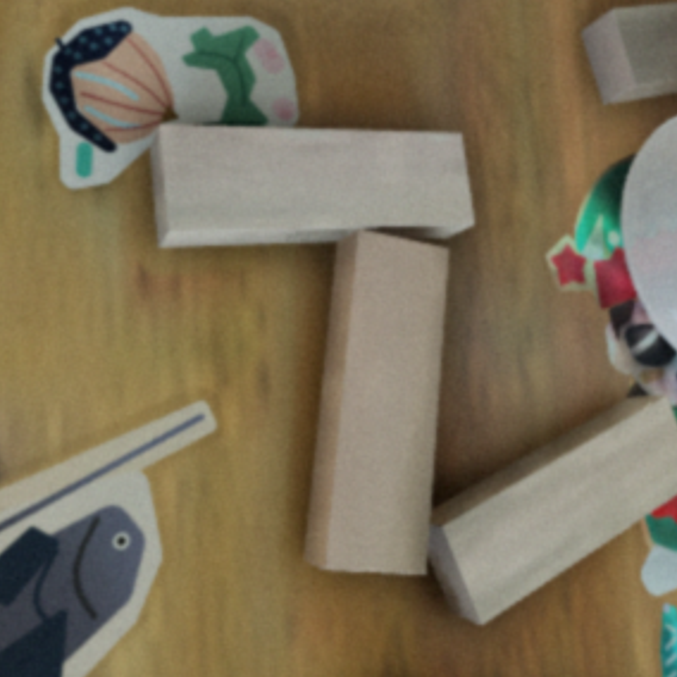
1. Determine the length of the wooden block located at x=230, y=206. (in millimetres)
77 millimeters.
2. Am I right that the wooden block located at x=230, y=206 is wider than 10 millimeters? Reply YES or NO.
YES.
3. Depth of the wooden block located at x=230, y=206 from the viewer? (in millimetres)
168 millimeters.
